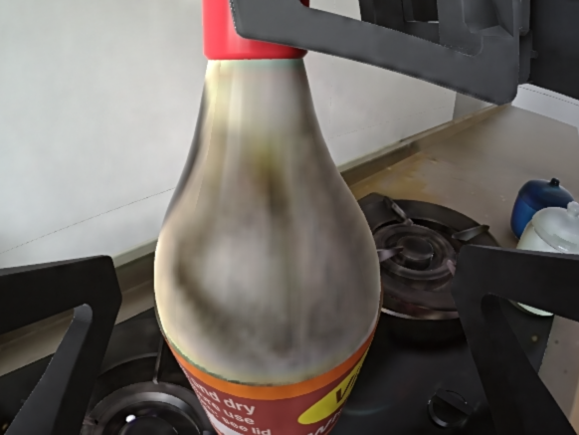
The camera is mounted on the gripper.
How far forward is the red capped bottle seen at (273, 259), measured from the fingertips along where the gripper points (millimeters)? 7
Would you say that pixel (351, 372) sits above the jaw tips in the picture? no
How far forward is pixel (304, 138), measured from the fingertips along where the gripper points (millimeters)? 20
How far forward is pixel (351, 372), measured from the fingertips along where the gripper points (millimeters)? 12
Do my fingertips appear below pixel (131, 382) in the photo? no
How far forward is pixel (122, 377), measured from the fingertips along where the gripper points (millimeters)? 132
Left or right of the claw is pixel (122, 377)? left
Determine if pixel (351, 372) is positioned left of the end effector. no
